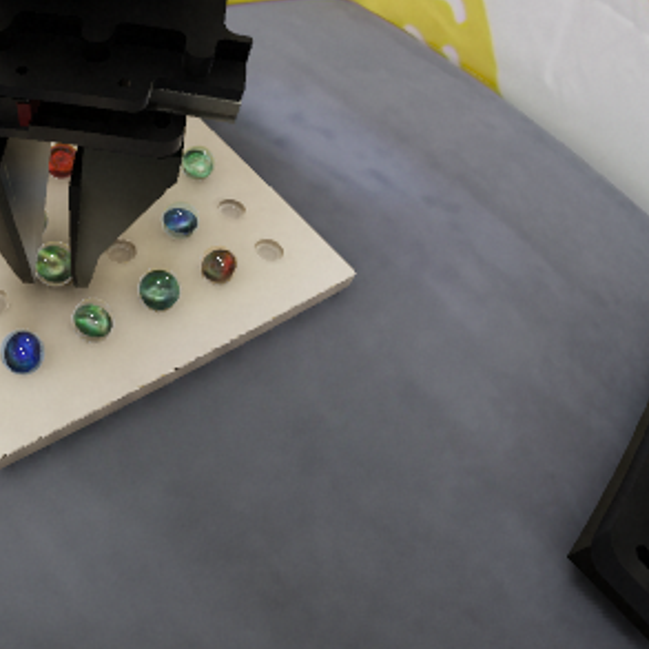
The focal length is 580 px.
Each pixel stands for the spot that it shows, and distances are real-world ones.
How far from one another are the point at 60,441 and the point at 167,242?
0.267 ft

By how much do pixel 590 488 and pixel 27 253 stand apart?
0.696ft

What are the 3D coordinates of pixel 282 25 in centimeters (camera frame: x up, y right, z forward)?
(19.9, -2.5, 35.3)

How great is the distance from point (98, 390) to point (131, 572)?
53mm

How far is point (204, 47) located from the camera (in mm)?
98

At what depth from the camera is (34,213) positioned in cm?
15.5

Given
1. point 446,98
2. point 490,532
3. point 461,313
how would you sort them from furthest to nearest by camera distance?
1. point 446,98
2. point 461,313
3. point 490,532

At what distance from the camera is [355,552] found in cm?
16.3

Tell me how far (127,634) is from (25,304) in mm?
104

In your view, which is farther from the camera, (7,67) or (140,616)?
(140,616)

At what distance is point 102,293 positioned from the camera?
0.18 m

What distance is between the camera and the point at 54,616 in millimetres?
125

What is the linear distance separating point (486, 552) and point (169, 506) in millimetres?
101

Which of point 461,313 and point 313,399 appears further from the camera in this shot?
point 461,313

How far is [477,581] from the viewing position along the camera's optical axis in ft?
0.55

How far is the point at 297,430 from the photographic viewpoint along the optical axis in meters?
0.18

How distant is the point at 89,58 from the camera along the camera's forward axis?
0.309 feet

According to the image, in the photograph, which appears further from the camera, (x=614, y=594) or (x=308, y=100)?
(x=308, y=100)

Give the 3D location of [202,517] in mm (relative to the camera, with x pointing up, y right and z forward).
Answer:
(-55, -33, 155)

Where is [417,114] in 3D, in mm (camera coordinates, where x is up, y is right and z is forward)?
(124, 57, 328)

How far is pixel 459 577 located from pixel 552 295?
148 mm

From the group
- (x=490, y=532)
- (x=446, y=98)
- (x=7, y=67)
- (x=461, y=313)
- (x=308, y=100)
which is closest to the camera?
(x=7, y=67)

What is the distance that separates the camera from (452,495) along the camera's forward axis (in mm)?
185
